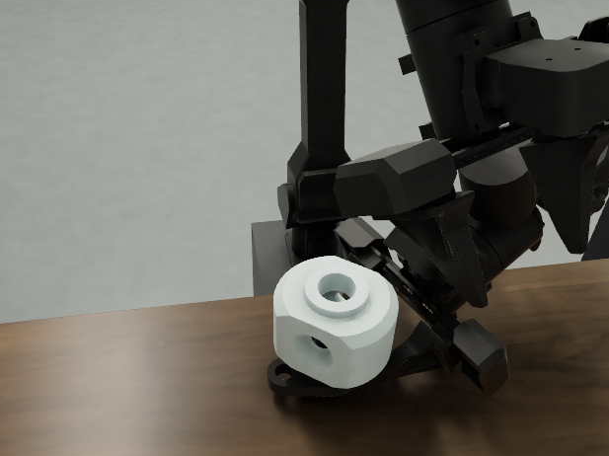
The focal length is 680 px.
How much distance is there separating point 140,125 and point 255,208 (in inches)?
21.82

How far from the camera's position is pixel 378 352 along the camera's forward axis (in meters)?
0.50

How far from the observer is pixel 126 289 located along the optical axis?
1649 mm

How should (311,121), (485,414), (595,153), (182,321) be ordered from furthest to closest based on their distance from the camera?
(311,121)
(182,321)
(485,414)
(595,153)

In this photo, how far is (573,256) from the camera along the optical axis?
5.858 ft

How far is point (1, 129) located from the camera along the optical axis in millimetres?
2130

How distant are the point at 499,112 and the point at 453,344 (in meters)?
0.24

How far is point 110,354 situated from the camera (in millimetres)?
595

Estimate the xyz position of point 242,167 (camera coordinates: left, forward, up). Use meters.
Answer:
(0.186, 2.023, 0.182)

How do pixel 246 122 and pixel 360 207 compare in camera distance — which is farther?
pixel 246 122

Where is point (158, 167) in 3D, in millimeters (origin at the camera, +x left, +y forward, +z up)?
(436, 2011, 181)

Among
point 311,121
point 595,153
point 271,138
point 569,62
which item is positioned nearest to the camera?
point 569,62

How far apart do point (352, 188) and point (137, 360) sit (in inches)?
12.77

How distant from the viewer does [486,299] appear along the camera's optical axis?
378 mm

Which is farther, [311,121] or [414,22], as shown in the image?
[311,121]

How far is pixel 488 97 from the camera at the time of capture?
34.0 centimetres

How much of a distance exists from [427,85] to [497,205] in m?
0.18

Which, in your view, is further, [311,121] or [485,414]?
[311,121]

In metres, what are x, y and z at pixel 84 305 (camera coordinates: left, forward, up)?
(0.527, 1.608, -0.186)

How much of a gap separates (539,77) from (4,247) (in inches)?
66.46

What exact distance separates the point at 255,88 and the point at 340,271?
1922mm

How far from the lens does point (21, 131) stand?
212.5cm

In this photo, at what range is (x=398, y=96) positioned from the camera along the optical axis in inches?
92.15
